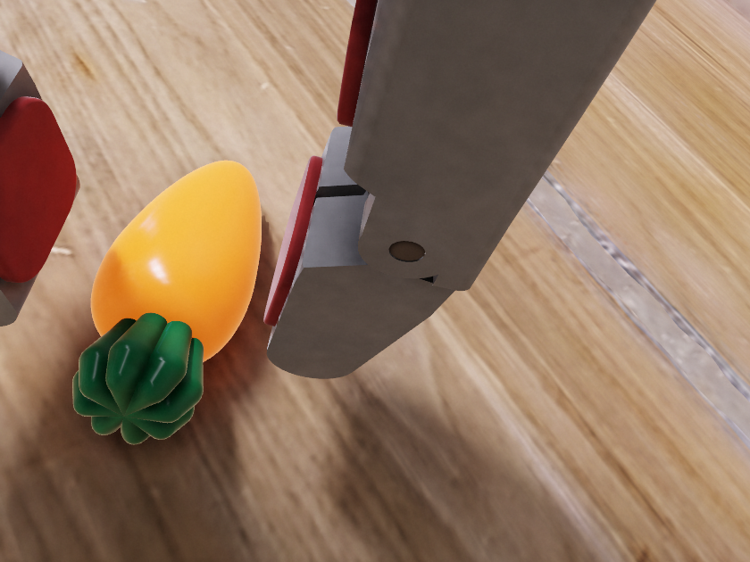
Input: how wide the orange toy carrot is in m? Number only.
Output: 0.035
